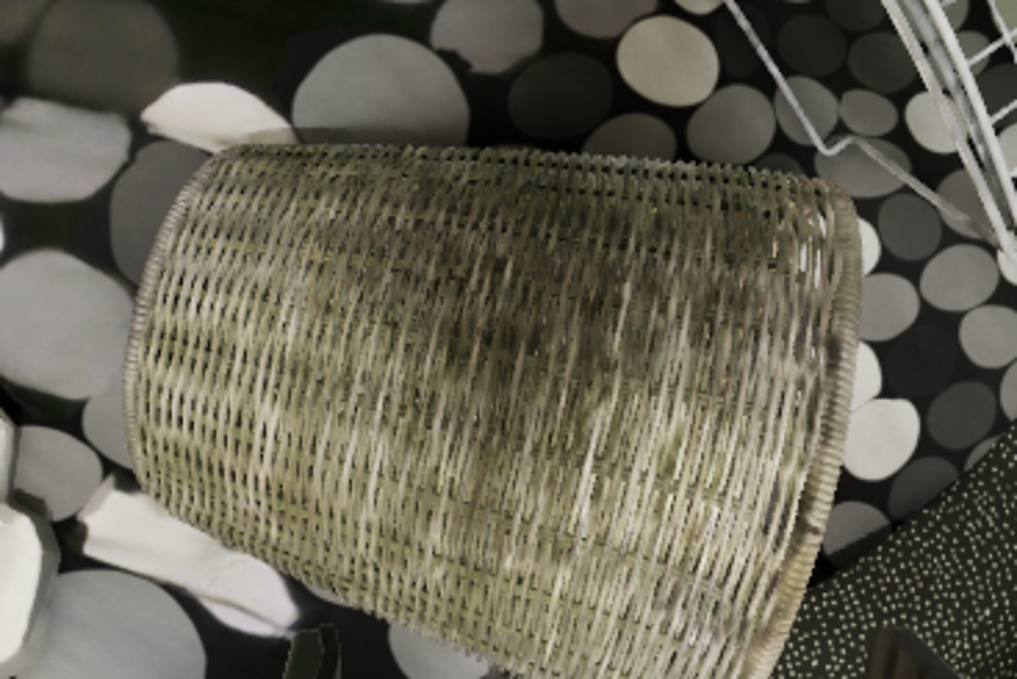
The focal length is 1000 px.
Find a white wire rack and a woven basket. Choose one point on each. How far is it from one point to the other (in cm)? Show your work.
White wire rack: at (985, 142), depth ≈ 35.6 cm
Woven basket: at (577, 544), depth ≈ 35.3 cm
Offset in the image plane ≈ 22.9 cm
Depth offset = 35.6 - 35.3 = 0.3 cm
Distance = √(offset in the image plane² + depth offset²) = √(22.9² + 0.3²) = 22.9 cm
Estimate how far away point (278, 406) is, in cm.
38.6
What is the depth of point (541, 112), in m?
0.502
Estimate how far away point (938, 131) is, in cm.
52.1
